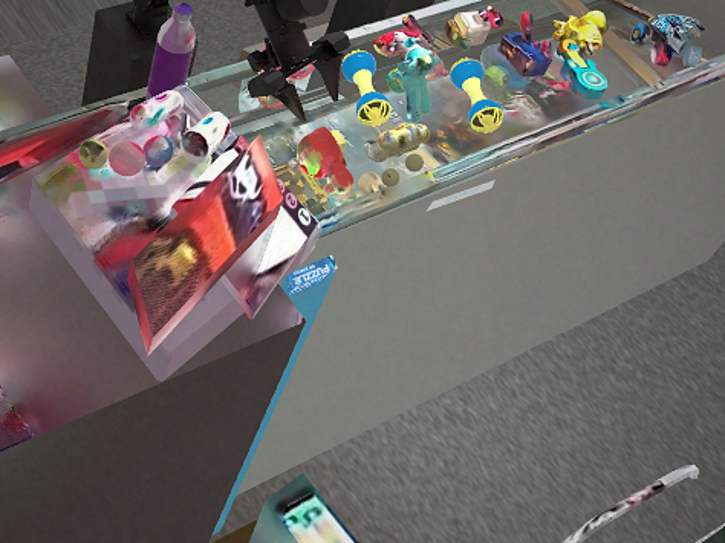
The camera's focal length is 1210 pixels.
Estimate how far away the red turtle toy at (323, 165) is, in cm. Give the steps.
Actual size ≈ 11.3 cm
Edges: (308, 134), (338, 194)
Apparent size = √((338 - 308)² + (194 - 134)²) = 67 px
Depth = focal length · actual size / apparent size = 1210 · 11.3 / 67 = 204.1 cm
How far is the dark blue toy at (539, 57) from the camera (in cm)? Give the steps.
Actual size ≈ 8.0 cm
Edges: (521, 76), (552, 45)
Apparent size = √((552 - 521)² + (76 - 45)²) = 44 px
Depth = focal length · actual size / apparent size = 1210 · 8.0 / 44 = 220.0 cm
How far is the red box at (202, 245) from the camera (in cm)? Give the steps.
Actual size ≈ 10.8 cm
Edges: (174, 218), (228, 269)
Apparent size = √((228 - 174)² + (269 - 218)²) = 74 px
Depth = focal length · actual size / apparent size = 1210 · 10.8 / 74 = 176.6 cm
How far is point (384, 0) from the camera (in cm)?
250.3
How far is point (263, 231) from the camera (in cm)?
183.6
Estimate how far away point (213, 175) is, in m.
1.884
